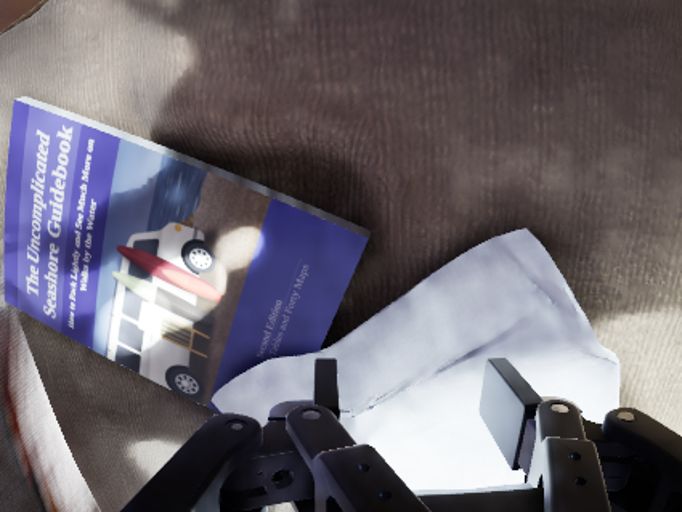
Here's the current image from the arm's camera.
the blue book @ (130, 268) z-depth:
28.1 cm
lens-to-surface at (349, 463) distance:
8.9 cm
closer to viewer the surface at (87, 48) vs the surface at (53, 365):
The surface at (87, 48)
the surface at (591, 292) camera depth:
23.3 cm
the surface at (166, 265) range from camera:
27.5 cm
